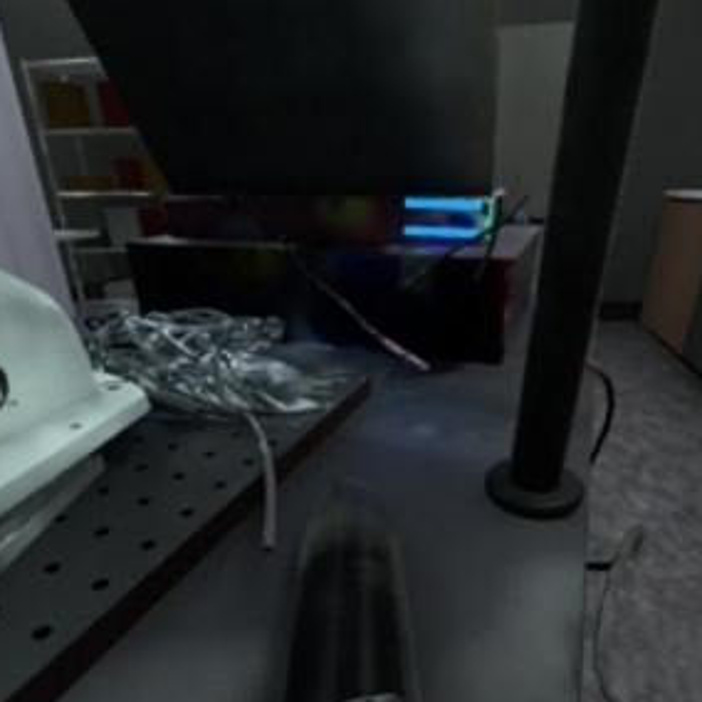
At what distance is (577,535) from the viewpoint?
0.227 meters

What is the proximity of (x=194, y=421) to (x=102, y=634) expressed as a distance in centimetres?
16.5

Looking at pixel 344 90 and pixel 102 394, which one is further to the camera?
pixel 344 90

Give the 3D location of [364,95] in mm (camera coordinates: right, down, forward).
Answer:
(14, -189, 468)

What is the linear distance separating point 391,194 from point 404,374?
0.600 feet

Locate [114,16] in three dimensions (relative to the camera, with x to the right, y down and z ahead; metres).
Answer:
(-0.185, -0.247, 0.482)

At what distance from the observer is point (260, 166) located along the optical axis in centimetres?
54.9

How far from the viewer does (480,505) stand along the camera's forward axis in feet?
0.831

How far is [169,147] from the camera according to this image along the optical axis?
56.3 centimetres

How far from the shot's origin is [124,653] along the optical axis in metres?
0.168

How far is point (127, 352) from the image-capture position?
1.539ft

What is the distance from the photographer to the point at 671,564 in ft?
4.280

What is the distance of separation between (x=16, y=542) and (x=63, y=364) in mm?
88

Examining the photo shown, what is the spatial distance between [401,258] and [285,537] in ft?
0.974

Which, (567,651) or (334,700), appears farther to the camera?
(567,651)

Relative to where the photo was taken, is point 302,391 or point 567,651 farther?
point 302,391

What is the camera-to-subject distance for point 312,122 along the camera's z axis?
499mm
